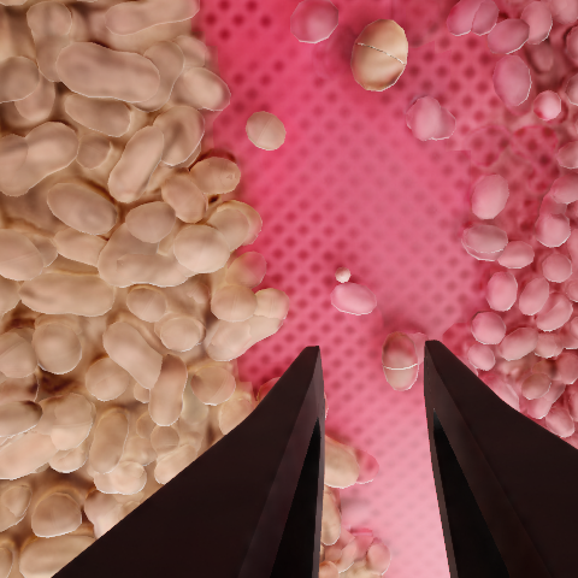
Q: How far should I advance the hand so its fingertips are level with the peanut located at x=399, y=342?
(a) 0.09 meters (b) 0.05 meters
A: b
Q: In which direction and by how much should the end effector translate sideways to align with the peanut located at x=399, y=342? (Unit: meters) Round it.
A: Right by 0.01 meters
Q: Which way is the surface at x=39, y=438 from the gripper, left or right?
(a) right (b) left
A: b
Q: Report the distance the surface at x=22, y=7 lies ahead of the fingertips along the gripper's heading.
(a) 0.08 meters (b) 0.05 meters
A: a
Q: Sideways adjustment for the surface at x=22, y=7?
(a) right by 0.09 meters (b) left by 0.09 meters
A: b
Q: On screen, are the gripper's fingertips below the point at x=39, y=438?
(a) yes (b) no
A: b
